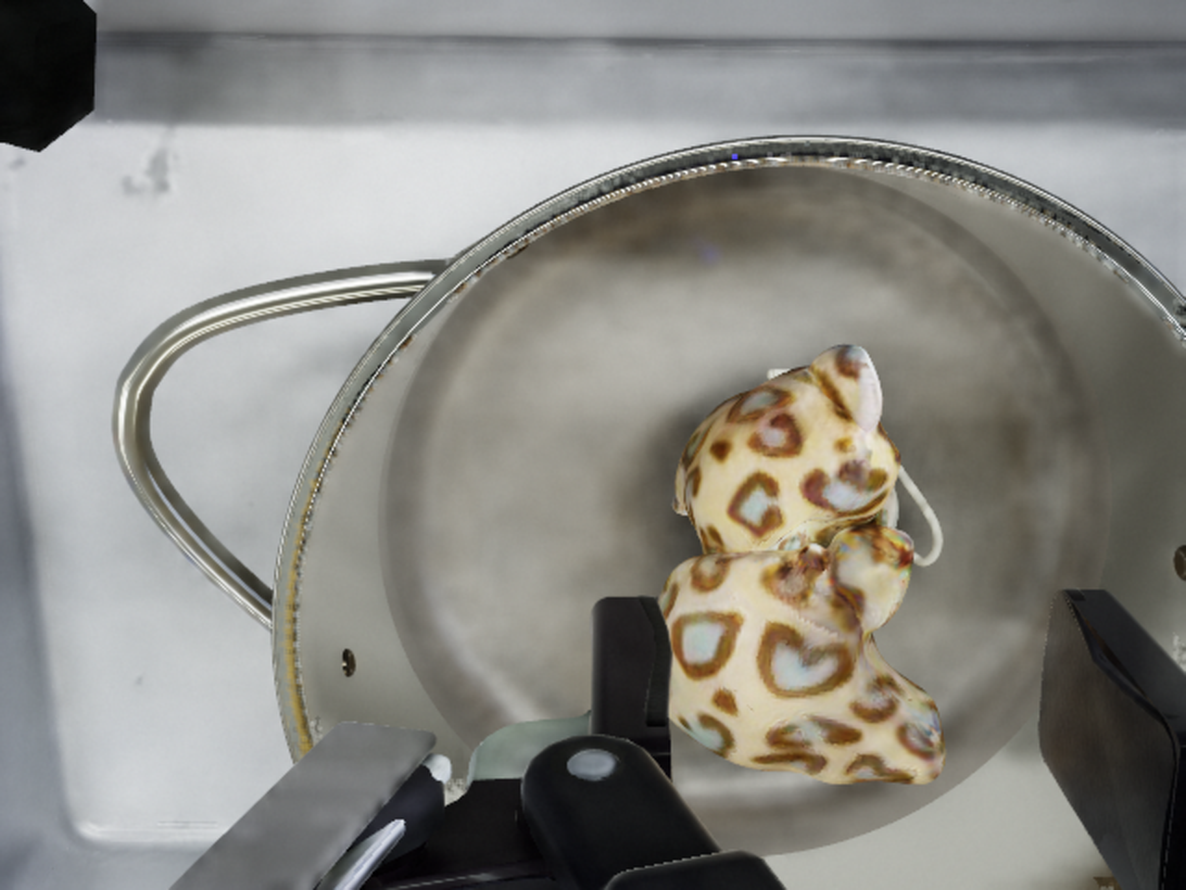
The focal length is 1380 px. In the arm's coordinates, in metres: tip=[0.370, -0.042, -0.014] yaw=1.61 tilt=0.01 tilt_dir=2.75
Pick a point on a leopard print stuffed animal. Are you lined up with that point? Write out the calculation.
Leopard print stuffed animal: at (812, 431)
Going straight down, the gripper lands at: (807, 554)
Error right in the picture ≈ 0.001 m
Error up in the picture ≈ 0.018 m
Picture right, in the arm's axes = (cos(yaw), sin(yaw)) = (cos(1.61), sin(1.61)) = (-0.039, 0.999)
Picture up, in the arm's axes = (-sin(yaw), cos(yaw)) = (-0.999, -0.039)
Move = error right × picture right + error up × picture up = 0.001 × (-0.039, 0.999) + 0.018 × (-0.999, -0.039) = (-0.018, 0.000) m
Target = tip + move = (0.370, -0.042) + (-0.018, 0.000) = (0.352, -0.042) m
Length of the move = √((-0.018)² + 0.000²) = 0.018 m
Lined up (within 0.02 m)? 0.018 < 0.02, so yes
